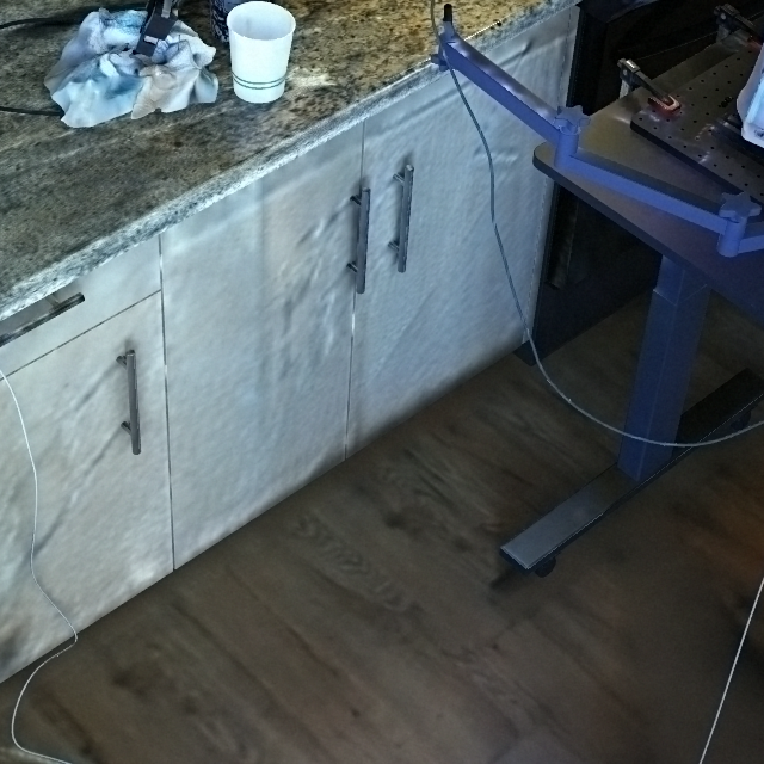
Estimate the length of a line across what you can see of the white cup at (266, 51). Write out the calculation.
Real size ≈ 7.7 cm
Endpoints: (230, 51), (290, 51)
Apparent size = 290 - 230 = 60 px
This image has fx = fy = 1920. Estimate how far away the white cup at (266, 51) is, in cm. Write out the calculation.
Distance from the camera = focal length × real size / apparent size = 1920 × 7.7 / 60 = 246.4 cm
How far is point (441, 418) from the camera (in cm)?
330.9
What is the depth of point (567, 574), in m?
3.073
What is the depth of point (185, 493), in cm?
285.0
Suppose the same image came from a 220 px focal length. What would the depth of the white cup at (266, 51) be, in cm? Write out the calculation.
Distance from the camera = focal length × real size / apparent size = 220 × 7.7 / 60 = 28.2 cm
